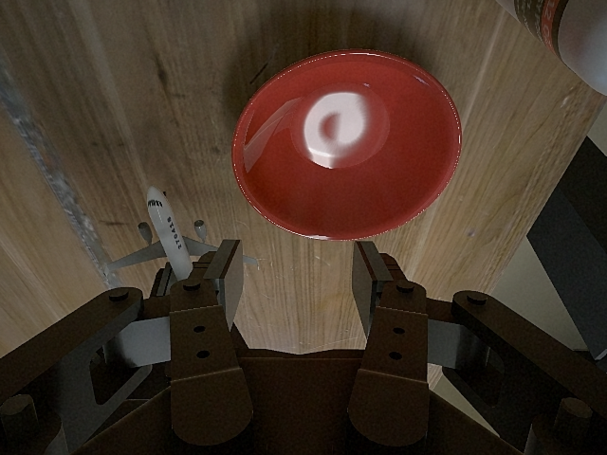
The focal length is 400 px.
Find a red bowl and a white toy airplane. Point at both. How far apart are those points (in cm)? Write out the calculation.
Red bowl: at (352, 139), depth ≈ 33.9 cm
White toy airplane: at (166, 243), depth ≈ 29.9 cm
Gap across the image ≈ 16.6 cm
Depth gap = 33.9 − 29.9 = 4.0 cm
Straight-line distance = √(gap across the image² + depth gap²) = √(16.6² + 4.0²) = 17.1 cm
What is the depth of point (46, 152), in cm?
35.1
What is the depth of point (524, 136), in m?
0.347
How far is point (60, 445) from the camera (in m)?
0.076
